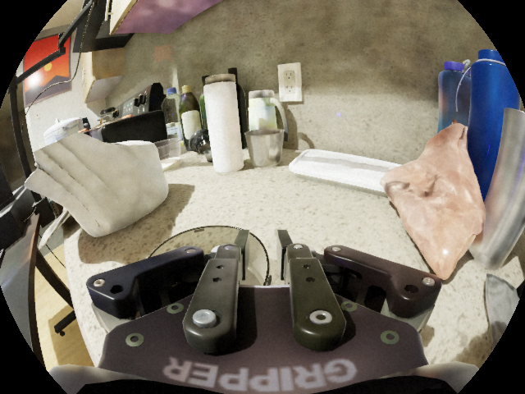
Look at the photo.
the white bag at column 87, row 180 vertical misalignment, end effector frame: Up: 5 cm.
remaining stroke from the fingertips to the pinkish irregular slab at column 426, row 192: 5 cm.
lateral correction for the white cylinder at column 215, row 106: Left.
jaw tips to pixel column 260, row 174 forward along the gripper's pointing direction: 27 cm.
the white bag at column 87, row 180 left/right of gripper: Left.
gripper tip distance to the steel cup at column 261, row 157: 31 cm.
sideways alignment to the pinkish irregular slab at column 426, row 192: Right: 21 cm.
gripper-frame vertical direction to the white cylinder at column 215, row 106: Up.
